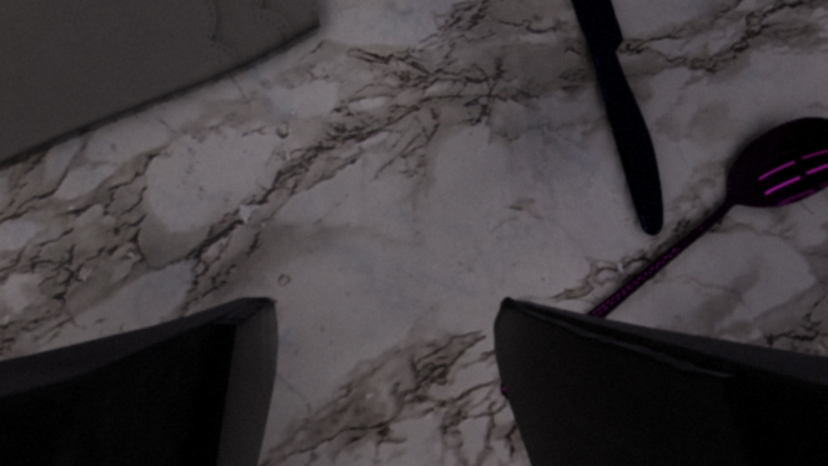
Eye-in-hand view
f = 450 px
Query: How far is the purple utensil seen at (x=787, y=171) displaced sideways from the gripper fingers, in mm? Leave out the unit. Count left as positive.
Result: -216
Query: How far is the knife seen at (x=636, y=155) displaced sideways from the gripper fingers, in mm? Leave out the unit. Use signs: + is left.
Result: -136
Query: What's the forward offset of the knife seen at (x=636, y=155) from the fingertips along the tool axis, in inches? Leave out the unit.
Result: 5.3
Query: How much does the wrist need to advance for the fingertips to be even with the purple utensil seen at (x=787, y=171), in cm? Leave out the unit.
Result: 13.2
